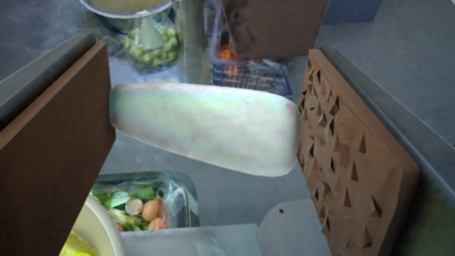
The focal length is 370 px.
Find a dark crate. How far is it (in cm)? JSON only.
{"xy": [283, 65], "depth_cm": 164.4}
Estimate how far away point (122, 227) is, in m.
0.83
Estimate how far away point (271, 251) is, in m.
0.85
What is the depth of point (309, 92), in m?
0.08
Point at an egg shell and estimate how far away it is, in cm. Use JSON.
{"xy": [131, 209], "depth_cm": 85.1}
